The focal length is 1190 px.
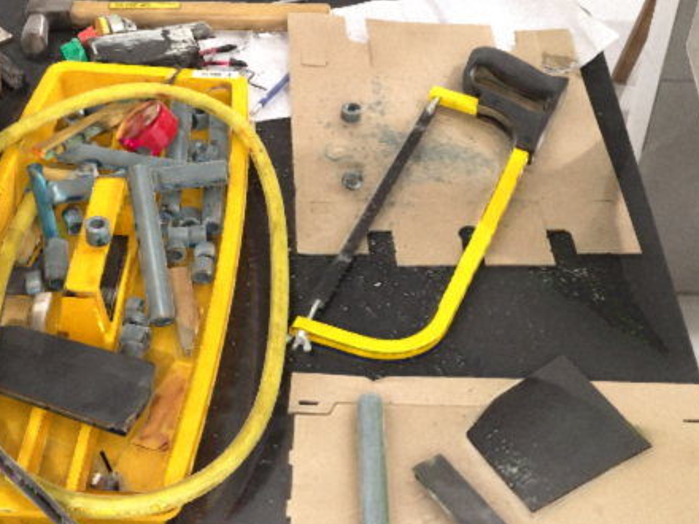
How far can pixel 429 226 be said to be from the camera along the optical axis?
1.048 meters

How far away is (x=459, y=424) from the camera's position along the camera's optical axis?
0.886 m

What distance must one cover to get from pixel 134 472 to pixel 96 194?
0.245m

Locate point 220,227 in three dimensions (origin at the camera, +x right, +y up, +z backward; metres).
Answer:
(-0.110, 0.029, -1.016)

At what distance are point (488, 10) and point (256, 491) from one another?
2.265 ft

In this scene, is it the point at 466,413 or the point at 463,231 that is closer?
the point at 466,413

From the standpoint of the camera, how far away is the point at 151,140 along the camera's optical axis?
1054 mm

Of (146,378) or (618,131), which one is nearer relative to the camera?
(146,378)

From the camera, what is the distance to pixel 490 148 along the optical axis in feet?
3.728

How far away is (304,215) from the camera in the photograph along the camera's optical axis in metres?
1.050

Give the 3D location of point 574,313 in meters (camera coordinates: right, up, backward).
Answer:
(0.187, -0.043, -0.982)

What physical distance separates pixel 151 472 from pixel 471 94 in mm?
527

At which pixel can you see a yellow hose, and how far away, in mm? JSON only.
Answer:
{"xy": [194, 99], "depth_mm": 1073}

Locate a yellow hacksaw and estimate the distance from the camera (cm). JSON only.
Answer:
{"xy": [512, 77], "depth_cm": 119.1}

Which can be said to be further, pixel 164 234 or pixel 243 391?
pixel 164 234

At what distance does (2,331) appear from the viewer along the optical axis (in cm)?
90.0

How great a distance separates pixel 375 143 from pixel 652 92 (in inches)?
30.11

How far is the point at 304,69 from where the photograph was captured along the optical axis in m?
1.200

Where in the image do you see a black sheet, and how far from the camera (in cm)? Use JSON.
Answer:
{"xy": [550, 419], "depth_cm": 89.2}

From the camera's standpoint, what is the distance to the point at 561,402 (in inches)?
35.59
